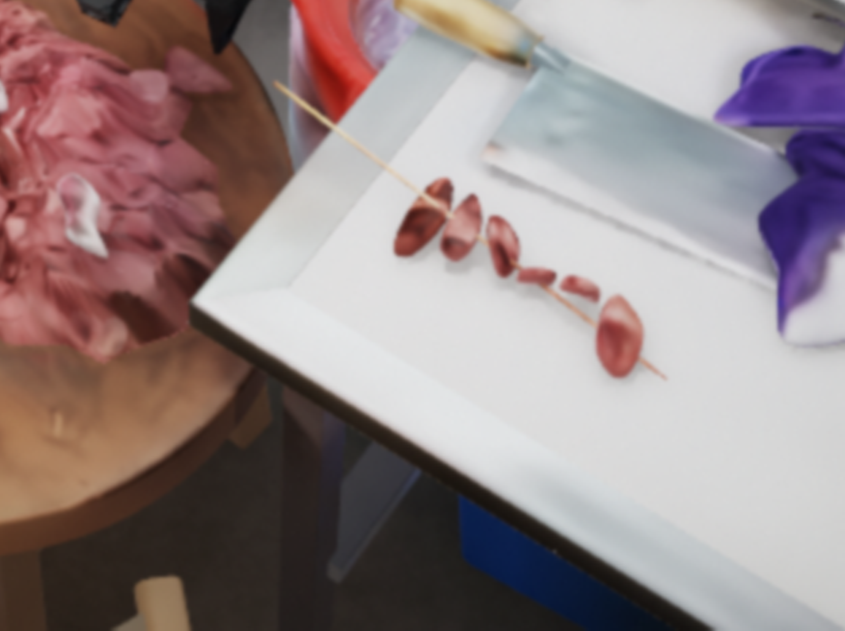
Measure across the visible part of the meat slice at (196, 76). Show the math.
Real size ≈ 4.9 cm
Opposite edges: (164, 60), (226, 91)
Size in the image = sqrt((226 - 164)^2 + (91 - 60)^2) = 69 px
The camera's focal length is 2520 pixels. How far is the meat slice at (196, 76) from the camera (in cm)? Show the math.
Distance from the camera = focal length * real size / size in the image = 2520 * 4.9 / 69 = 179.0 cm
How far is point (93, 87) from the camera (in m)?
1.69
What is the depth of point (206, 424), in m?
1.59
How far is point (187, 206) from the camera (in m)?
1.66
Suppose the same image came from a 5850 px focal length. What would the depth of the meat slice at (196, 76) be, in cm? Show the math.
Distance from the camera = focal length * real size / size in the image = 5850 * 4.9 / 69 = 415.4 cm
